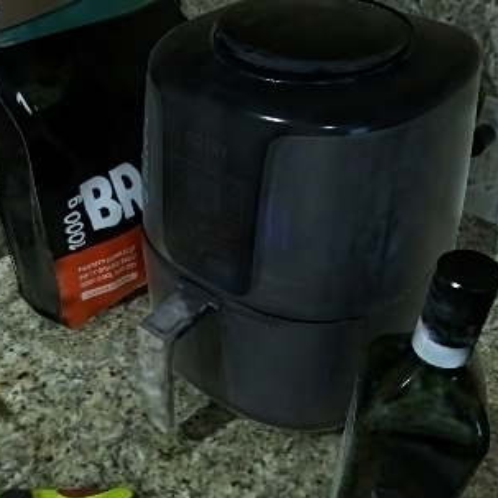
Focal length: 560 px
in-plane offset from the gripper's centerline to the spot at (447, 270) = Right by 0.11 m, then up by 0.04 m
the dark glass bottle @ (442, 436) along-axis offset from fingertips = 0.13 m
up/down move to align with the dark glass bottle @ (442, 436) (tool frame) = Down by 0.05 m
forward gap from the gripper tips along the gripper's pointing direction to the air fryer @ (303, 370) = 0.30 m
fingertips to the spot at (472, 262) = 0.18 m
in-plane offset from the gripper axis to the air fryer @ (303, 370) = Right by 0.06 m, then down by 0.08 m
